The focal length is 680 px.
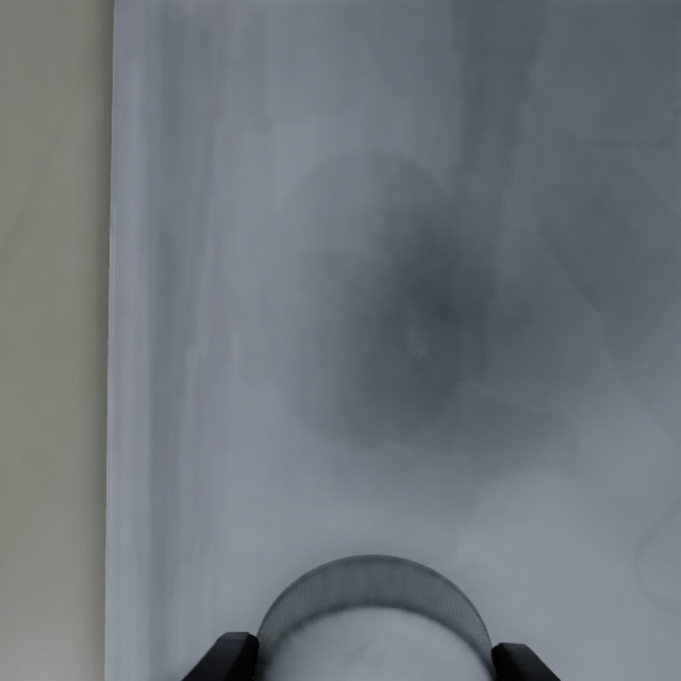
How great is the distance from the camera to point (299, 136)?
13.3cm

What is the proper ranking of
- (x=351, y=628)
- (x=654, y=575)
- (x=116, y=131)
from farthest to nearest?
(x=654, y=575) → (x=116, y=131) → (x=351, y=628)

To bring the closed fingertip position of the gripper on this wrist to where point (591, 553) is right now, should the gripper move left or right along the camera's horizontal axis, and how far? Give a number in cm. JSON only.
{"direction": "right", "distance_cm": 4.8}

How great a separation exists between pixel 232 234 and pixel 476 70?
0.057m

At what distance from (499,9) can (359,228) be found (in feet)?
0.162

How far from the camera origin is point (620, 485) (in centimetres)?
14.2

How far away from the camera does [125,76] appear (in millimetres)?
123

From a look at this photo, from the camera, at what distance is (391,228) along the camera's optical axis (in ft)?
0.444

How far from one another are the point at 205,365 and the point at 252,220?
0.031 metres

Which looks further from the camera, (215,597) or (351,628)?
(215,597)

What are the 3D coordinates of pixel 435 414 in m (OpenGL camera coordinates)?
(0.020, -0.015, -0.140)

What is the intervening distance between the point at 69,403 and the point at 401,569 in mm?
80

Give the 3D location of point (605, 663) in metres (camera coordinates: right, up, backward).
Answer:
(0.058, -0.070, -0.148)

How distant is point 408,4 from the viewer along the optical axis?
130 millimetres

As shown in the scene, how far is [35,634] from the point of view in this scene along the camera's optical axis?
0.152 meters

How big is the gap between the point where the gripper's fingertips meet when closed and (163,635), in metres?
0.053

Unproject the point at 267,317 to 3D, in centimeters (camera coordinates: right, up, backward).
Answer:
(-1.5, 0.5, -13.8)

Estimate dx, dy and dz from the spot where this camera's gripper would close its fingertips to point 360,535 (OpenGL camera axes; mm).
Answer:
(-1, 16, -33)

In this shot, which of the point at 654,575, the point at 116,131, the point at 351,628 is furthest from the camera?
the point at 654,575

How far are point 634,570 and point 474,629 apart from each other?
0.058 meters

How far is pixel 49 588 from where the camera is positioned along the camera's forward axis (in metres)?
0.150

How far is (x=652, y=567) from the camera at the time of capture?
5.68 inches

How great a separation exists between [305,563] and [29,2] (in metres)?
0.127

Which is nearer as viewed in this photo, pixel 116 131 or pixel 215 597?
pixel 116 131

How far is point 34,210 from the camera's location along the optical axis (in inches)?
5.48

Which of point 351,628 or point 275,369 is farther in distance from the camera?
point 275,369
